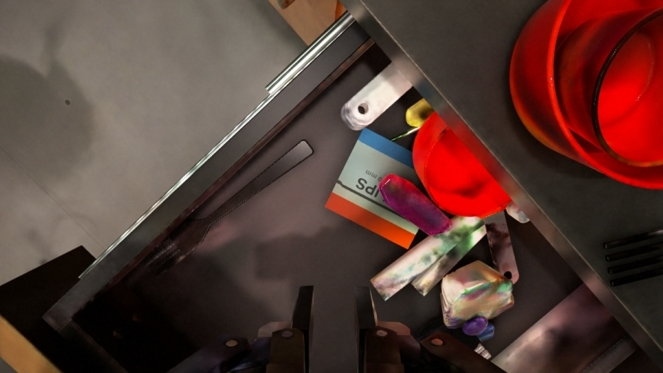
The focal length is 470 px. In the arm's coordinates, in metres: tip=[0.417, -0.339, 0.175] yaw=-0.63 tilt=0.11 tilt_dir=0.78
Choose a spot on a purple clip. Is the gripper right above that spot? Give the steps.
Purple clip: at (429, 223)
Where the gripper would land: (329, 228)
Gap right in the image ≈ 0.069 m
Gap up in the image ≈ 0.012 m
Image right, in the arm's axes = (cos(yaw), sin(yaw)) = (cos(-0.63), sin(-0.63)) = (0.808, -0.589)
Image up, in the arm's axes = (-sin(yaw), cos(yaw)) = (0.589, 0.808)
Move = gap right · image right + gap up · image up = 0.069 · (0.808, -0.589) + 0.012 · (0.589, 0.808) = (0.063, -0.031) m
Target = tip + move = (0.417, -0.339) + (0.063, -0.031) = (0.480, -0.370) m
Distance to move = √(0.063² + (-0.031)²) = 0.070 m
Lined up (within 0.02 m)? 0.070 ≥ 0.02, so no
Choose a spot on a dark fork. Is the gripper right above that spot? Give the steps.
Dark fork: at (300, 152)
Where the gripper would land: (329, 228)
Gap right in the image ≈ -0.022 m
Gap up in the image ≈ 0.059 m
Image right, in the arm's axes = (cos(yaw), sin(yaw)) = (cos(-0.63), sin(-0.63)) = (0.808, -0.589)
Image up, in the arm's axes = (-sin(yaw), cos(yaw)) = (0.589, 0.808)
Move = gap right · image right + gap up · image up = -0.022 · (0.808, -0.589) + 0.059 · (0.589, 0.808) = (0.017, 0.061) m
Target = tip + move = (0.417, -0.339) + (0.017, 0.061) = (0.434, -0.278) m
Distance to move = √(0.017² + 0.061²) = 0.063 m
Lined up (within 0.02 m)? 0.063 ≥ 0.02, so no
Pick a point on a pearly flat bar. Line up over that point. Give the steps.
Pearly flat bar: at (443, 250)
Where the gripper would land: (329, 228)
Gap right in the image ≈ 0.085 m
Gap up in the image ≈ -0.013 m
Image right, in the arm's axes = (cos(yaw), sin(yaw)) = (cos(-0.63), sin(-0.63)) = (0.808, -0.589)
Image up, in the arm's axes = (-sin(yaw), cos(yaw)) = (0.589, 0.808)
Move = gap right · image right + gap up · image up = 0.085 · (0.808, -0.589) + (-0.013) · (0.589, 0.808) = (0.061, -0.061) m
Target = tip + move = (0.417, -0.339) + (0.061, -0.061) = (0.478, -0.400) m
Distance to move = √(0.061² + (-0.061)²) = 0.086 m
Lined up before the move (within 0.02 m)? 0.086 ≥ 0.02, so no
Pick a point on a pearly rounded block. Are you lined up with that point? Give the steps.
Pearly rounded block: at (468, 307)
Where the gripper would land: (329, 228)
Gap right in the image ≈ 0.101 m
Gap up in the image ≈ -0.052 m
Image right, in the arm's axes = (cos(yaw), sin(yaw)) = (cos(-0.63), sin(-0.63)) = (0.808, -0.589)
Image up, in the arm's axes = (-sin(yaw), cos(yaw)) = (0.589, 0.808)
Move = gap right · image right + gap up · image up = 0.101 · (0.808, -0.589) + (-0.052) · (0.589, 0.808) = (0.051, -0.102) m
Target = tip + move = (0.417, -0.339) + (0.051, -0.102) = (0.468, -0.441) m
Distance to move = √(0.051² + (-0.102)²) = 0.114 m
Lined up (within 0.02 m)? 0.114 ≥ 0.02, so no
